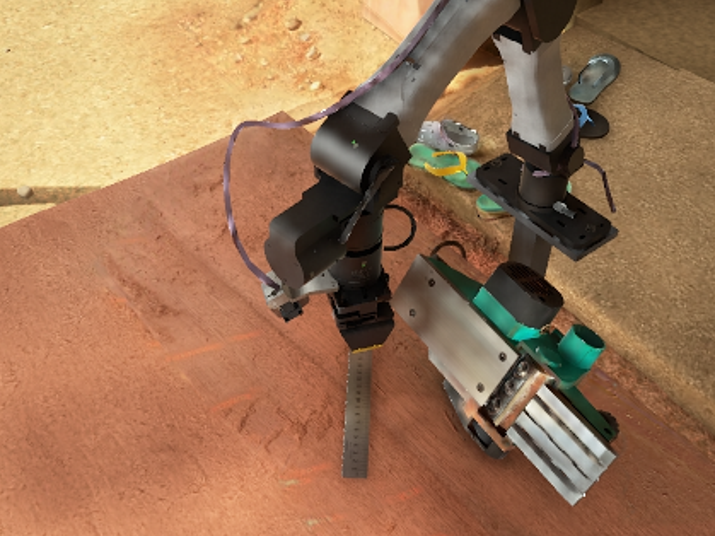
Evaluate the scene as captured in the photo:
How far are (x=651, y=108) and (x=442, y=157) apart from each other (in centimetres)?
55.9

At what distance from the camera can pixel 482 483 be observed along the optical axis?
2.964ft

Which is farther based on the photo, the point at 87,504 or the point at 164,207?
the point at 164,207

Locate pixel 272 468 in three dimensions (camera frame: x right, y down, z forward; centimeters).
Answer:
(-9.2, 21.6, 90.8)

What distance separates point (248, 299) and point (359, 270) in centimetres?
25.2

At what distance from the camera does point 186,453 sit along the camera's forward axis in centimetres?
91.4

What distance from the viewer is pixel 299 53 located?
8.988ft

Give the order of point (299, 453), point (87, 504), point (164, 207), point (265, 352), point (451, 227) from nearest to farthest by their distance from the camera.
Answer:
point (87, 504)
point (299, 453)
point (265, 352)
point (164, 207)
point (451, 227)

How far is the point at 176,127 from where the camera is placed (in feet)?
8.266

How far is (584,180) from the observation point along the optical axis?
2.143 m

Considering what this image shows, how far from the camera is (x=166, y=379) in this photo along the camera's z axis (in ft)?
3.229

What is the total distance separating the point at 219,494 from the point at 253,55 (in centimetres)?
209.0

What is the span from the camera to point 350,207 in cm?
80.1

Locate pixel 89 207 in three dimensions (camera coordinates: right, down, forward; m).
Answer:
(-0.382, -0.086, 1.196)

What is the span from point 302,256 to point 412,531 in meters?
0.306

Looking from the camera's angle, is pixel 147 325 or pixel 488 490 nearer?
pixel 488 490

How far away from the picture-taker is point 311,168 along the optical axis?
1268 mm

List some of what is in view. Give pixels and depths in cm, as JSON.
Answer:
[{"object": "green electric planer", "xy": [471, 330], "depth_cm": 91.4}, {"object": "grey blue flip flop", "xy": [592, 87], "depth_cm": 234.0}]
